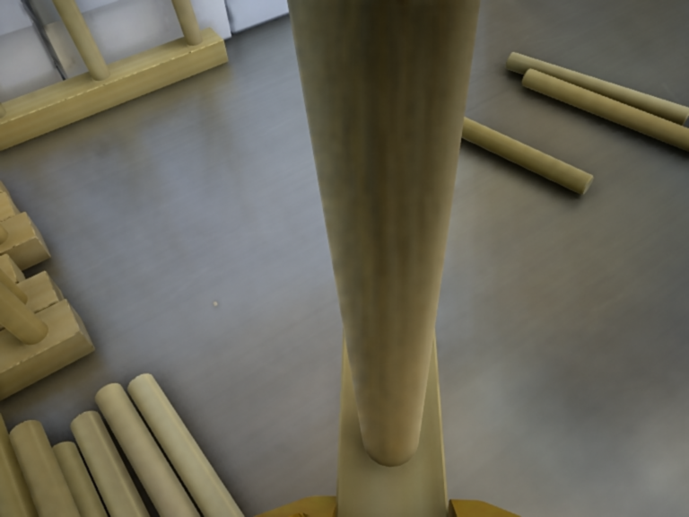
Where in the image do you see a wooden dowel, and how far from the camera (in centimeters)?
[390,189], 3.2 centimeters

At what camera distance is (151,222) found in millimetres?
245

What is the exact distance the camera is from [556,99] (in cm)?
28.4

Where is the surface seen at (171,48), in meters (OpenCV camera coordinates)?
(-0.094, -0.113, 0.305)

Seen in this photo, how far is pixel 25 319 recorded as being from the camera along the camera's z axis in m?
0.184

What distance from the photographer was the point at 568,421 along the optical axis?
0.183 metres

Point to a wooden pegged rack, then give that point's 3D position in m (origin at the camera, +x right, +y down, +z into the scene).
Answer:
(70, 97), at (-0.137, -0.080, 0.281)

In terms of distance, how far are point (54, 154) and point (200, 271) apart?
0.112 meters

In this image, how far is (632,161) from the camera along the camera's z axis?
257mm

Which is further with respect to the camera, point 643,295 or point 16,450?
point 643,295

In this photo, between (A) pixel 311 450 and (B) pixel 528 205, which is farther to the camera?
(B) pixel 528 205

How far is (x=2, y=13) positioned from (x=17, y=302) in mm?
160

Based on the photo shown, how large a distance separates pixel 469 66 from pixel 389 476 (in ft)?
0.245

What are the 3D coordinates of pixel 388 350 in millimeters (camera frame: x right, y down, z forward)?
(4, 8, 51)

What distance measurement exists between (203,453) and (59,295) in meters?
0.087

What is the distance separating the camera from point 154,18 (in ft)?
0.987

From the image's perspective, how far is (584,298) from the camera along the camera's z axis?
0.212 m

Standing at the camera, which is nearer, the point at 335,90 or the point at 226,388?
the point at 335,90

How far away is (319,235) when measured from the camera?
0.776 ft
